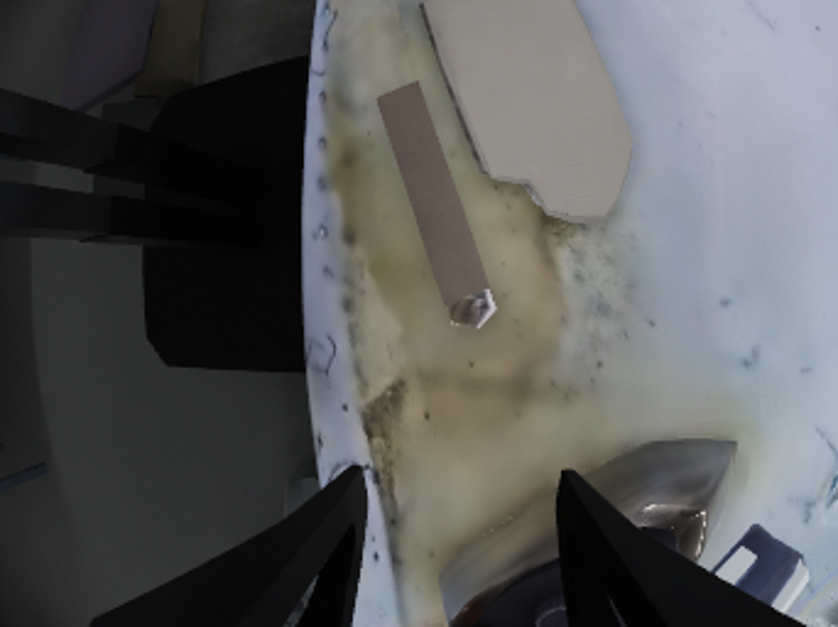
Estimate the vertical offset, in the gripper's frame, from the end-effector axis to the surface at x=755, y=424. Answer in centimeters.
down: 5.9 cm
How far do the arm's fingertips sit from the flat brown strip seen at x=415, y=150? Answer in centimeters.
17.5 cm
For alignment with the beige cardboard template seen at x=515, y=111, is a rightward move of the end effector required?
yes
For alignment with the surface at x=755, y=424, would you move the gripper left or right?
right
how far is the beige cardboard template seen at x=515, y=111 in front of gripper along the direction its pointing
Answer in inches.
6.1 in
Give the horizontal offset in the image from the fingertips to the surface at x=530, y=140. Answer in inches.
right: 1.2 in
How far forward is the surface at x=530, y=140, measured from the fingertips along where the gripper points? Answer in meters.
0.148 m
